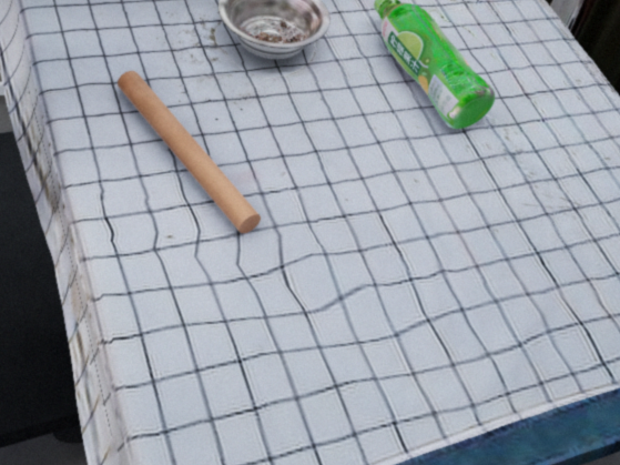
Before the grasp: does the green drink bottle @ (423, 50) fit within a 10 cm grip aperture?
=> Yep
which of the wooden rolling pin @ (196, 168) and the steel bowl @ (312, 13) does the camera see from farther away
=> steel bowl
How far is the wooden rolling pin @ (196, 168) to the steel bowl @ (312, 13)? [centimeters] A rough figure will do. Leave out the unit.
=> 30
